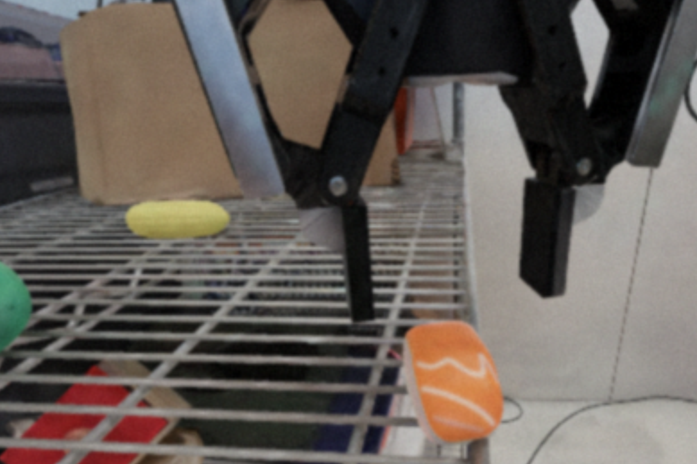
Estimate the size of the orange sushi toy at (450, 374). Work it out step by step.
Real span ≈ 4.6 cm
Opposite edges: (437, 322), (467, 443)
Span in the image = √((467 − 437)² + (443 − 322)²) = 125 px
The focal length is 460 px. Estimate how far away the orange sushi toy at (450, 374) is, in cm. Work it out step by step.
Depth = focal length × real span / span in the image = 460 × 4.6 / 125 = 16.9 cm
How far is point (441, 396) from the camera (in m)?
0.156
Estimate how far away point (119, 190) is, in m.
0.525
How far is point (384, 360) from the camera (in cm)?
21.4
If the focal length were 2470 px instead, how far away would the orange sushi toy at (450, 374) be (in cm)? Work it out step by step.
Depth = focal length × real span / span in the image = 2470 × 4.6 / 125 = 90.9 cm
